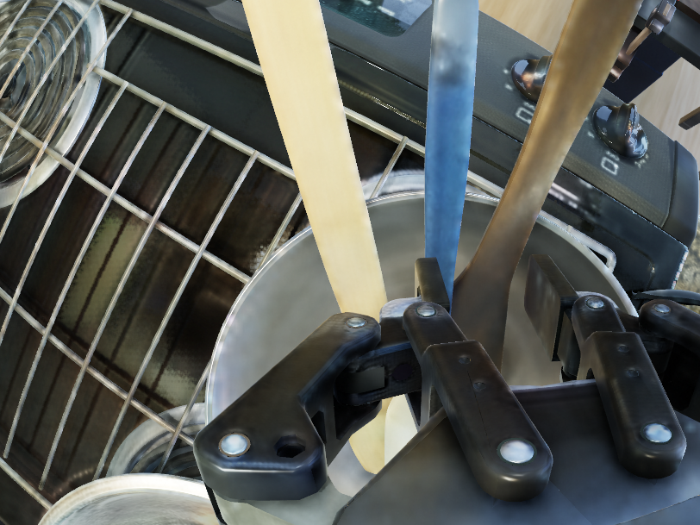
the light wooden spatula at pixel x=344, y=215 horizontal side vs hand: Left
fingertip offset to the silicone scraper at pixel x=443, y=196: 1.1cm left / 2.2cm up / 3.1cm forward
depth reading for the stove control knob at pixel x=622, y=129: 35.3cm
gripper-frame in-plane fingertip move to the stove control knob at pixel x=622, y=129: 15.1cm right / 3.0cm up
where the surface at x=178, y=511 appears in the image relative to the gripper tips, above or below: Below
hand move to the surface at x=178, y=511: 17.8cm left / 20.2cm down / 4.4cm forward
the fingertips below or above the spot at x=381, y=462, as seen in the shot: Above
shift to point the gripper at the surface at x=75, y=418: 28.5cm left / 17.6cm down
